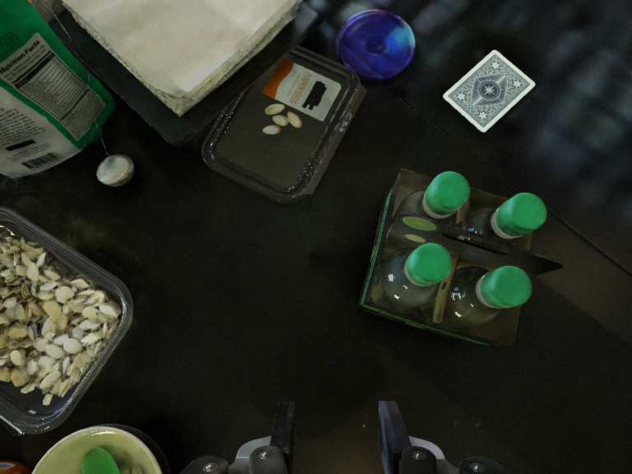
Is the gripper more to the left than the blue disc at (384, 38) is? Yep.
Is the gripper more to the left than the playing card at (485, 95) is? Yep.
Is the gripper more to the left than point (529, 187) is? Yep.
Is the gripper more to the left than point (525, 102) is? Yep.
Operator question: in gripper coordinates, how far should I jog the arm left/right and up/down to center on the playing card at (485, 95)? 18.1 centimetres to the right, 21.1 centimetres up.
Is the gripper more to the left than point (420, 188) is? Yep.
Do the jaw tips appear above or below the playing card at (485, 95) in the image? Below.
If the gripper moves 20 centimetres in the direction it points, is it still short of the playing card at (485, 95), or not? Yep.
